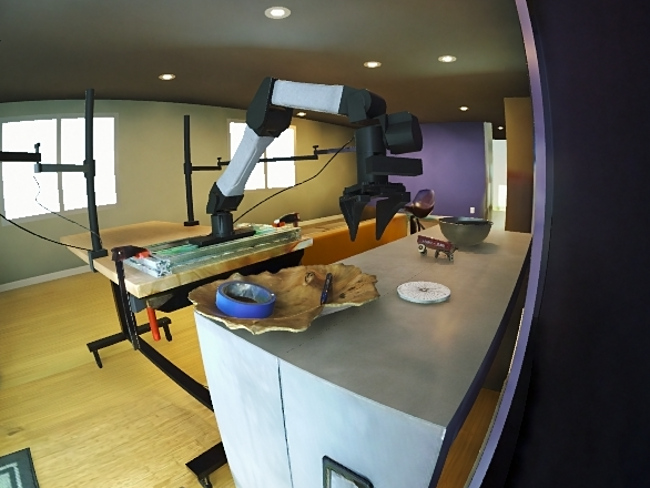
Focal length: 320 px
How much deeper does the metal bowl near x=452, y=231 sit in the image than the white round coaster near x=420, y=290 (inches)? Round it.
14 inches
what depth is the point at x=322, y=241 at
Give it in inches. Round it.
101 inches
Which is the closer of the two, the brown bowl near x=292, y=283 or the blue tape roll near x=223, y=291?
the blue tape roll
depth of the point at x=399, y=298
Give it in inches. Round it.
22 inches
